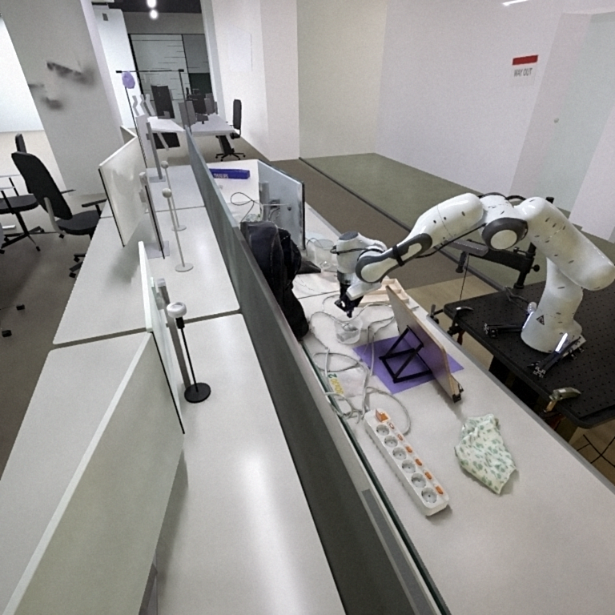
Which object lies further away from the lens, the wooden board at (408, 324) or the clear plastic container at (319, 255)?
the clear plastic container

Need depth of the clear round container at (339, 331) from the camera. Give it in inches. A rough figure will do.
57 inches

The white power strip at (418, 473) and the spot at (239, 588): which one is nearer to the camera?
the spot at (239, 588)

